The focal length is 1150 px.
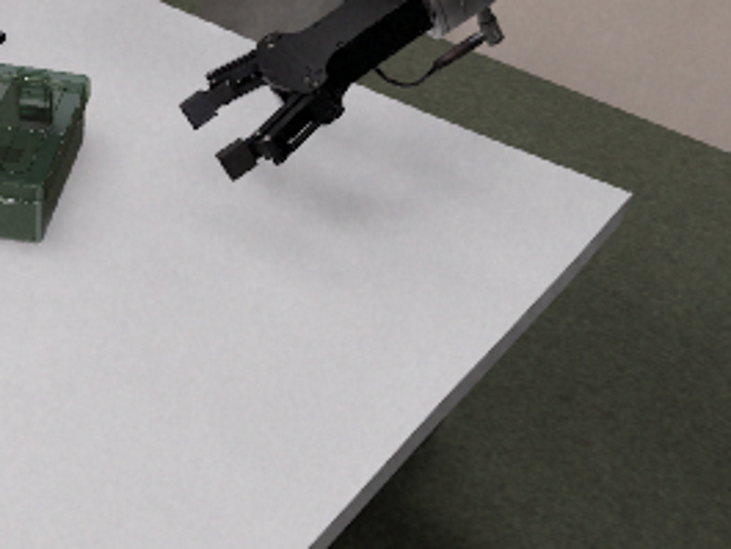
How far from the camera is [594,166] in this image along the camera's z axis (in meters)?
2.19

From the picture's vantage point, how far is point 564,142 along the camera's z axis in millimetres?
2247

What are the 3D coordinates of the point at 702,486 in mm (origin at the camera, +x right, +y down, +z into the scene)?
(436, 283, 1597)

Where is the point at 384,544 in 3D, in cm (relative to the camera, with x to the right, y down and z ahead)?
(2.2, 33.4, 142.1)

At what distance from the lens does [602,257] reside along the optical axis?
1.97 metres

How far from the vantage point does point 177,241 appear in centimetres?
70.8

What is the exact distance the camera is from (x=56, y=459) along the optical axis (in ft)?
1.81

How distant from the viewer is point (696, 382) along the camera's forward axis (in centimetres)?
176.4

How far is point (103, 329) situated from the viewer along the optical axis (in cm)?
63.3

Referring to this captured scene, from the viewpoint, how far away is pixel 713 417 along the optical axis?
5.606 ft

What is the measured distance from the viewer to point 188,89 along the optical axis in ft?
2.80
